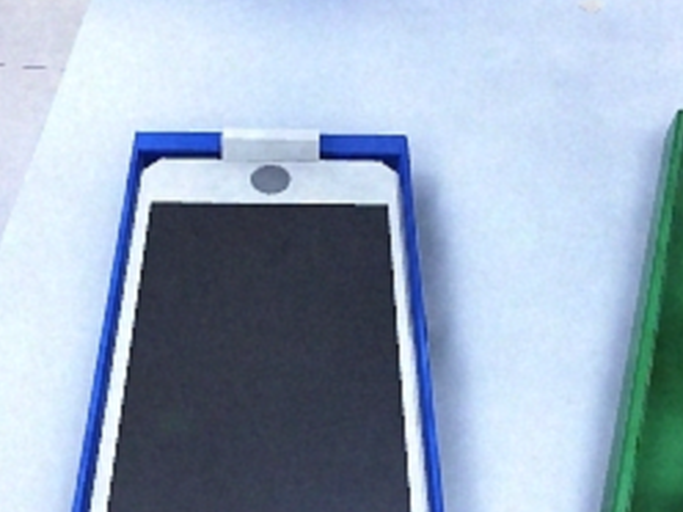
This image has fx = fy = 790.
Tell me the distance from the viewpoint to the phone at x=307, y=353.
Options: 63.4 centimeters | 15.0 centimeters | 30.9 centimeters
15.0 centimeters
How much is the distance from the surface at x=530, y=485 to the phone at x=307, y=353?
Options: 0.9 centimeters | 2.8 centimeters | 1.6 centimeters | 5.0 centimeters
5.0 centimeters
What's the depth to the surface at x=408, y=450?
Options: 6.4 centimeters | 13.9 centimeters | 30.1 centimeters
13.9 centimeters
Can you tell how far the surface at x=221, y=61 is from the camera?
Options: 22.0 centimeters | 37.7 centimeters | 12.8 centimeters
22.0 centimeters
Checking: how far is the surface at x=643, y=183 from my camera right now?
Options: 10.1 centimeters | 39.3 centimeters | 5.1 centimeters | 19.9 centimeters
19.9 centimeters
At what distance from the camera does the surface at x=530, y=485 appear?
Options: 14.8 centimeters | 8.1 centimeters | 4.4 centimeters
14.8 centimeters
